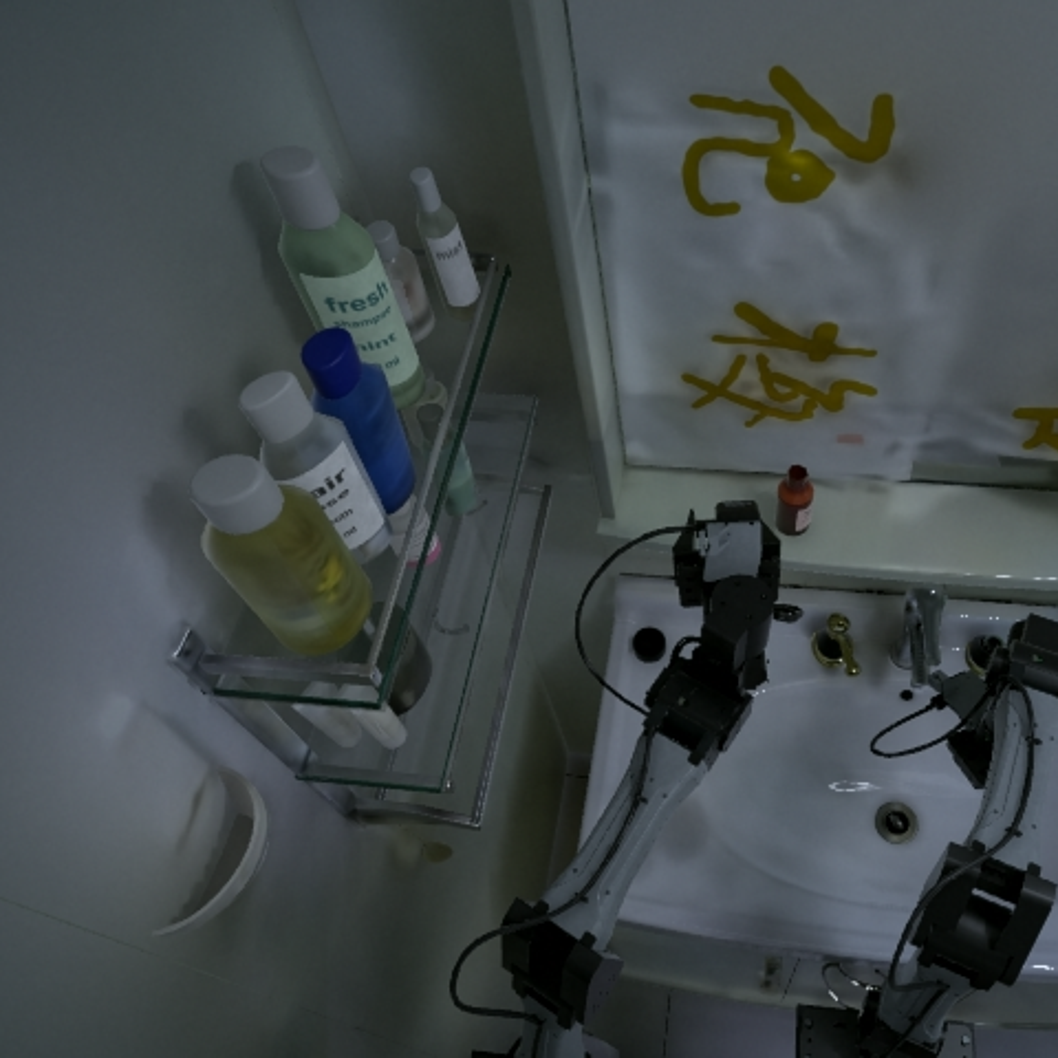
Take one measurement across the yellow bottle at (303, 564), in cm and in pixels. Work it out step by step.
True size ~ 7.4 cm
Edges: (247, 602), (341, 539)
Apparent size = sqrt((341 - 247)**2 + (602 - 539)**2) = 113 px
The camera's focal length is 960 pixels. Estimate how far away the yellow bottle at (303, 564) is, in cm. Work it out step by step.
Depth = focal length * true size / apparent size = 960 * 7.4 / 113 = 62.9 cm
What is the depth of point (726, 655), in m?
0.843
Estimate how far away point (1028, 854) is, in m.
0.815
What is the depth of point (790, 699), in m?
1.422
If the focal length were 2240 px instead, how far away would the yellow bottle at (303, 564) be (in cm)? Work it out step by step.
Depth = focal length * true size / apparent size = 2240 * 7.4 / 113 = 146.7 cm
